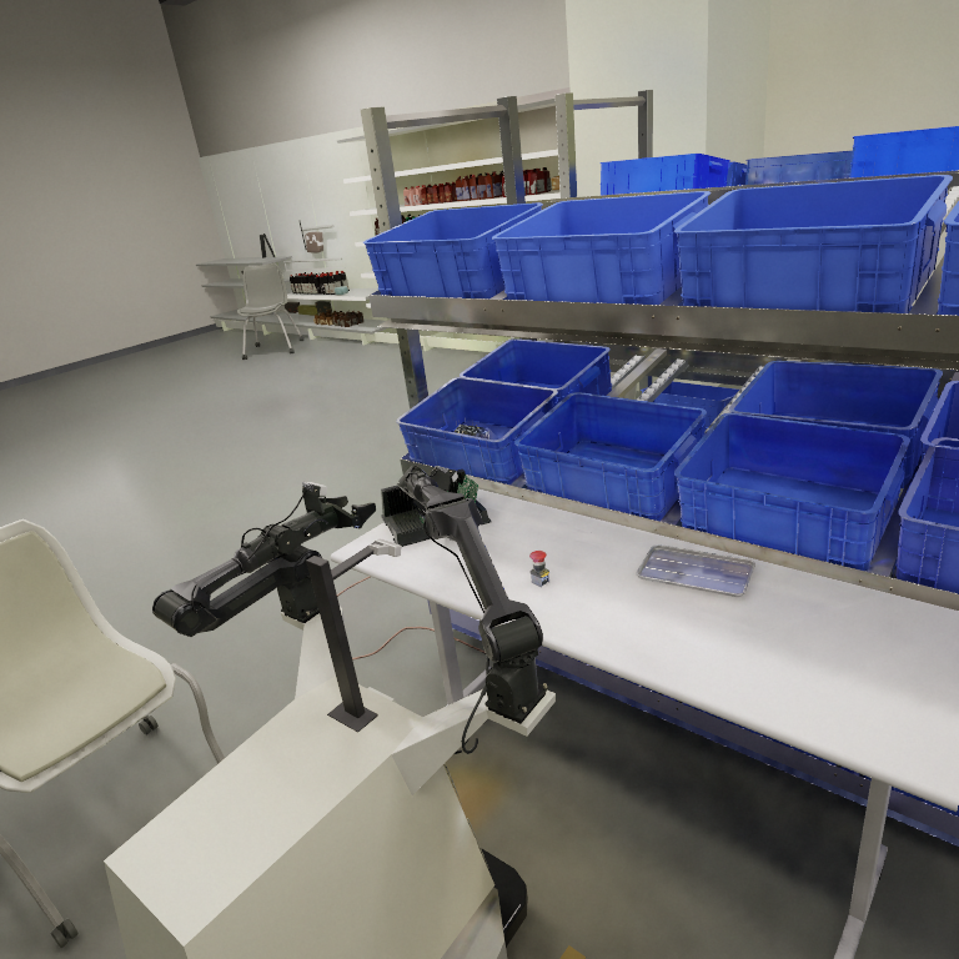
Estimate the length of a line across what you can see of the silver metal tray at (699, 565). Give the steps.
True size ~ 23.6 cm
Edge pixels: (643, 561), (750, 579)
Apparent size = sqrt((750 - 643)**2 + (579 - 561)**2) = 109 px
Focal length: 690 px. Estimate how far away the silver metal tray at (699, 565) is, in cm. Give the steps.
Distance = focal length * true size / apparent size = 690 * 23.6 / 109 = 149.4 cm
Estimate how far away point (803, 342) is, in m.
1.329
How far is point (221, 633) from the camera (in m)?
2.848
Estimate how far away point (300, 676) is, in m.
1.462
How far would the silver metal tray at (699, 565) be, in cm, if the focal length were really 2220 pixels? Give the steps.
Distance = focal length * true size / apparent size = 2220 * 23.6 / 109 = 480.7 cm
